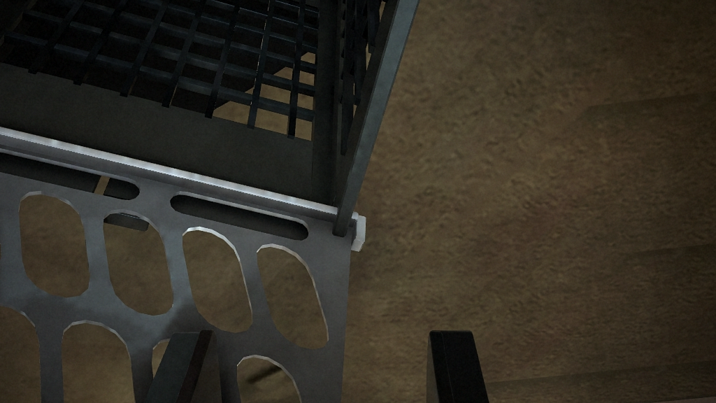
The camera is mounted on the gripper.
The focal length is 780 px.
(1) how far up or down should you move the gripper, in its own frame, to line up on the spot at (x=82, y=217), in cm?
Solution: up 1.7
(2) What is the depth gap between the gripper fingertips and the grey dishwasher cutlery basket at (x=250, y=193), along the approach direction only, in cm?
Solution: 4.6
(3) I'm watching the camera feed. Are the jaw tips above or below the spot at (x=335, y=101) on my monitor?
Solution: below
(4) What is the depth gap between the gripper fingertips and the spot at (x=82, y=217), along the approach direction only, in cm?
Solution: 3.1
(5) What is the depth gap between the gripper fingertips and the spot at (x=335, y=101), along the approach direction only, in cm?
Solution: 10.5
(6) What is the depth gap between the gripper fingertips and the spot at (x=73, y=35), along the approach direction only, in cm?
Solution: 19.8
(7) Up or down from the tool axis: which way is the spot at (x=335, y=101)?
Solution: up
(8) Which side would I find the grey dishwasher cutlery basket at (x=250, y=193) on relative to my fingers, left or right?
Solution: left
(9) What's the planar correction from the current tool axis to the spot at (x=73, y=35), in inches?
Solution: left 4.2; up 1.0
